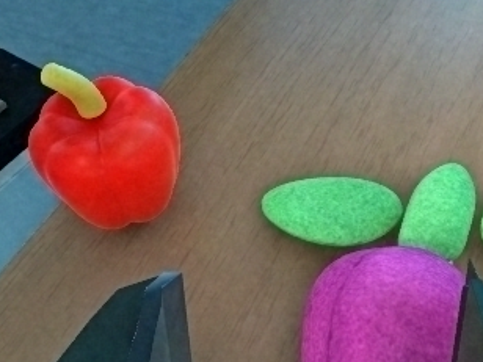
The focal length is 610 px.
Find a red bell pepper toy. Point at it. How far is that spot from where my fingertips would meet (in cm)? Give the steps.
Where the fingertips would meet: pixel (320, 325), depth ≈ 11.6 cm
Red bell pepper toy: pixel (96, 162), depth ≈ 18.1 cm
Forward = object depth − fingertip depth = 18.1 − 11.6 = 6.5 cm
Right of the fingertips ≈ -6.4 cm
Down from the fingertips ≈ -3.3 cm
Total distance = √(forward² + right² + down²) = √(6.5² + (-6.4)² + (-3.3)²) = 9.7 cm
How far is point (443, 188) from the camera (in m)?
0.20
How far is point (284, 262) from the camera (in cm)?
21.7
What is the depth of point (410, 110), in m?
0.26
